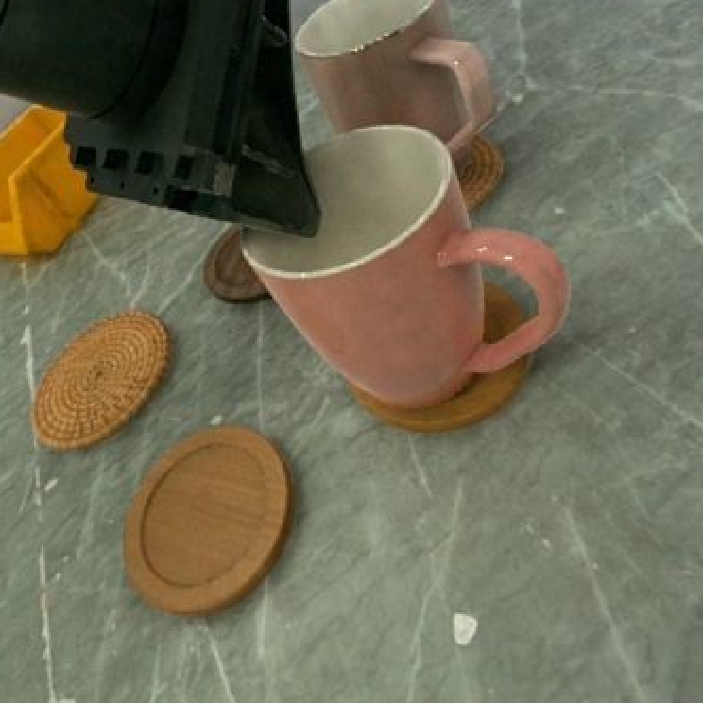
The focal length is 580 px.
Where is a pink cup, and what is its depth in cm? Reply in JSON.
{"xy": [363, 310], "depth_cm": 19.8}
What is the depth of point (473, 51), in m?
0.265
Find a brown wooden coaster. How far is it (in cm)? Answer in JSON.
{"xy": [186, 564], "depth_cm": 26.5}
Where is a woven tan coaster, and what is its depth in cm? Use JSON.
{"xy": [118, 352], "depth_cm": 39.6}
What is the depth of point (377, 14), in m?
0.349
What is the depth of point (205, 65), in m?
0.160
